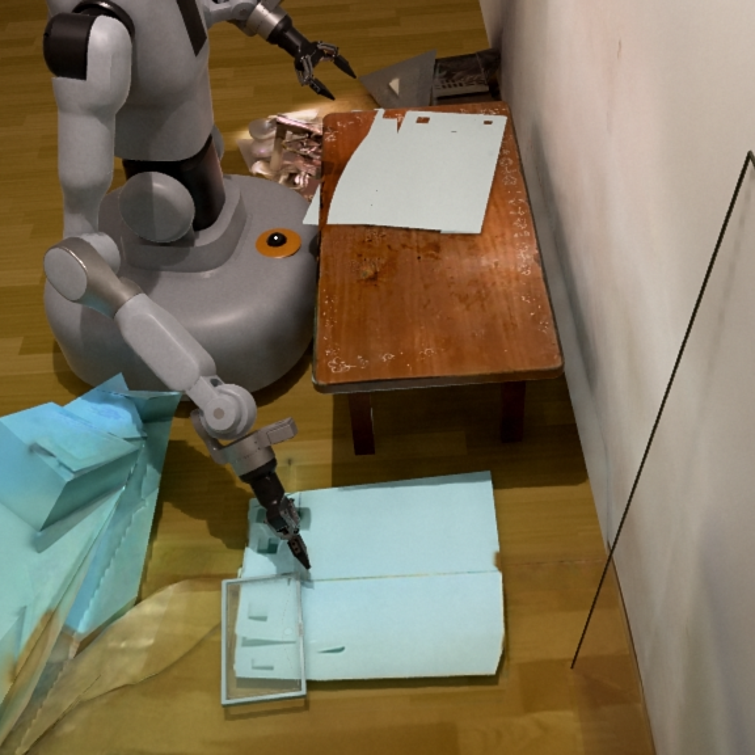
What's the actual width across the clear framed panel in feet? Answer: 0.5 ft
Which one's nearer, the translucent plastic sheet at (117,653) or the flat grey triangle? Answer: The translucent plastic sheet
